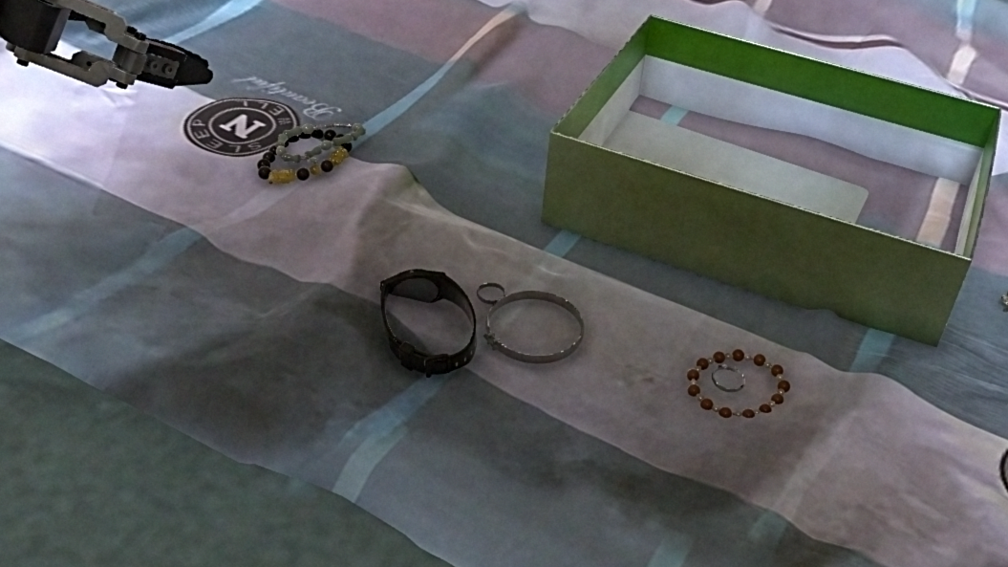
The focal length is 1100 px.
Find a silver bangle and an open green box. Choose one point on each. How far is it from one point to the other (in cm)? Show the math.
Silver bangle: pixel (546, 359), depth ≈ 64.6 cm
Open green box: pixel (644, 178), depth ≈ 70.4 cm
Gap in the image plane ≈ 12.5 cm
Depth gap = 70.4 − 64.6 = 5.8 cm
Straight-line distance = √(gap in the image plane² + depth gap²) = √(12.5² + 5.8²) = 13.8 cm
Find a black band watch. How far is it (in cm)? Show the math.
Pixel: (436, 286)
Edge pixels: (385, 330), (474, 311)
Span in the image = √((474 − 385)² + (330 − 311)²) = 91 px
Physical span ≈ 5.3 cm
Distance = focal length × physical span ÷ span in the image = 1100 × 5.3 ÷ 91 = 64.1 cm
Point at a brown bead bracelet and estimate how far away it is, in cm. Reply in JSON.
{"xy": [707, 403], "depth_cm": 62.4}
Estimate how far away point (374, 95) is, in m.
0.882
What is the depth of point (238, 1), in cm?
97.0
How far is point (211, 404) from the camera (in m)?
0.597
